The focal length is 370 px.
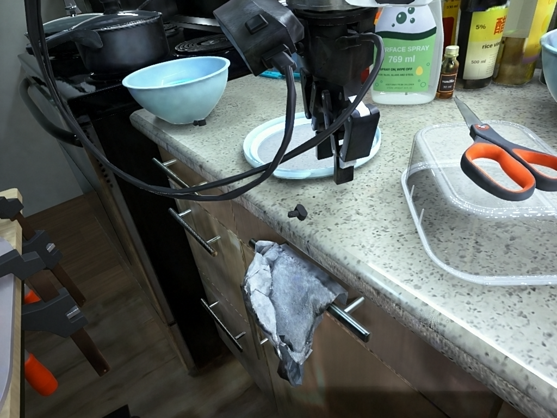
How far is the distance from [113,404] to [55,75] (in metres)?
0.966

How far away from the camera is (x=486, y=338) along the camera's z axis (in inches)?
9.88

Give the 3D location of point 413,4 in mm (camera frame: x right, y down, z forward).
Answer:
(99, -149, 270)

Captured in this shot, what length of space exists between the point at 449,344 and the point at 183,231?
771mm

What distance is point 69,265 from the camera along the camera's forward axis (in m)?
1.737

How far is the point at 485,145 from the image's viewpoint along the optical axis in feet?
1.057

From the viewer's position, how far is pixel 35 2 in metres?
0.286

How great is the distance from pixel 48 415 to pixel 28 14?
1.283 m

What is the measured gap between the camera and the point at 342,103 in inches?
13.55

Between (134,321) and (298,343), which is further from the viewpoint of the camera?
(134,321)

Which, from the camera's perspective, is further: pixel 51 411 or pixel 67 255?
pixel 67 255

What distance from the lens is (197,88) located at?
58.5 cm

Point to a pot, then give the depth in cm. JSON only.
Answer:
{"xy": [93, 49], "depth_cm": 74.5}

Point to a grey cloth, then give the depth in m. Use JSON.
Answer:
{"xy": [270, 290], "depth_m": 0.435}

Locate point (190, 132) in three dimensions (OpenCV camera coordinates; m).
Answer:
(-0.147, -0.128, 0.619)

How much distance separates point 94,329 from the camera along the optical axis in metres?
1.408

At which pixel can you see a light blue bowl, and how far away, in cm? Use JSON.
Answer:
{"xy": [171, 98], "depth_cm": 58.2}

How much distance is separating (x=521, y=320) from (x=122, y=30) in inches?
31.39

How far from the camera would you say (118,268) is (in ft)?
5.508

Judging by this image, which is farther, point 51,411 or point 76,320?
point 51,411
